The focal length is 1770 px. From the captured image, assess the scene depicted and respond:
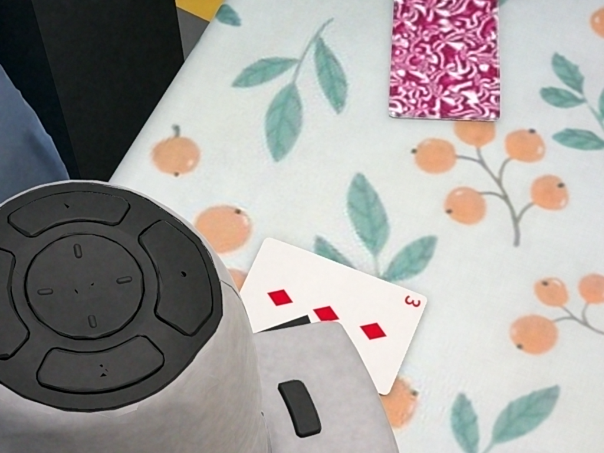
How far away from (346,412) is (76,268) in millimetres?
167

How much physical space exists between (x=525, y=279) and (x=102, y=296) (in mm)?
432

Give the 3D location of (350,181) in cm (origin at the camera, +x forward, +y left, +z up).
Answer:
(90.0, -2.4, 2.3)

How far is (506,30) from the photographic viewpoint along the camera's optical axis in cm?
94.0

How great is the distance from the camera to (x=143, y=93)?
1281mm

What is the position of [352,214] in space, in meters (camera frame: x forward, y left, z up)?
(0.892, -0.025, 0.006)

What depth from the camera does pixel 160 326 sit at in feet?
1.545

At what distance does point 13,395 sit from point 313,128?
1.549ft

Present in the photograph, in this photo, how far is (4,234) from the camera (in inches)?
18.82

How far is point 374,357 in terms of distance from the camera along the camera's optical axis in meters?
0.853

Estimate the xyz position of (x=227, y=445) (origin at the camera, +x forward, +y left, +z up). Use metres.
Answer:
(0.511, 0.021, -0.063)

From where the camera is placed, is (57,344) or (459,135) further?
(459,135)

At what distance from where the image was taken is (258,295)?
0.870 metres

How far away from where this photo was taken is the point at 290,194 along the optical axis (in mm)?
898

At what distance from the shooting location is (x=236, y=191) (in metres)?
0.899

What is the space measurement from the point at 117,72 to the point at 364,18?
1.033 ft

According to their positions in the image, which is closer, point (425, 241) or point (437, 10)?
point (425, 241)

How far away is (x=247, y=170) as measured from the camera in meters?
0.905

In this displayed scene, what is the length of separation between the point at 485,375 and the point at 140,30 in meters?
0.471

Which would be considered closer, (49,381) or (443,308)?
(49,381)

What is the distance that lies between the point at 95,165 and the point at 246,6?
1.088 ft

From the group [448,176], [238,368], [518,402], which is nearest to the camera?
[238,368]

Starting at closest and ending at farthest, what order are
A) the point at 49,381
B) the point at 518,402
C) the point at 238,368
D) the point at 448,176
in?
the point at 49,381 < the point at 238,368 < the point at 518,402 < the point at 448,176
